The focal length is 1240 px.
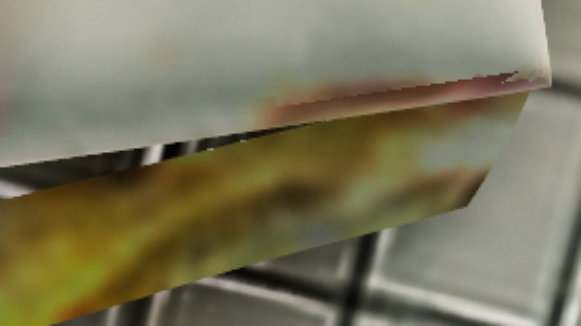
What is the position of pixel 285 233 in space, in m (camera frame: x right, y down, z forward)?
(-0.001, 0.012, 0.215)

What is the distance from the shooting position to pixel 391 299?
23.4 cm

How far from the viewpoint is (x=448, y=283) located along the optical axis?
235 millimetres

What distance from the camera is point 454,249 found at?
235 millimetres

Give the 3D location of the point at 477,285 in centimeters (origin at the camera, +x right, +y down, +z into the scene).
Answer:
(3.5, 2.3, 23.6)

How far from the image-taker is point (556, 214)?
9.36 inches

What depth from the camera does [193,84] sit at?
0.188m

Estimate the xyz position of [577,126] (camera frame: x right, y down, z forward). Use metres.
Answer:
(0.054, -0.007, 0.238)

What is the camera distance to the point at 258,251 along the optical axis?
0.217 meters

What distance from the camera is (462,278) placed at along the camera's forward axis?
23.5 cm

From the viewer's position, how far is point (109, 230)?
204mm

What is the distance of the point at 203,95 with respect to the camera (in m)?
0.189
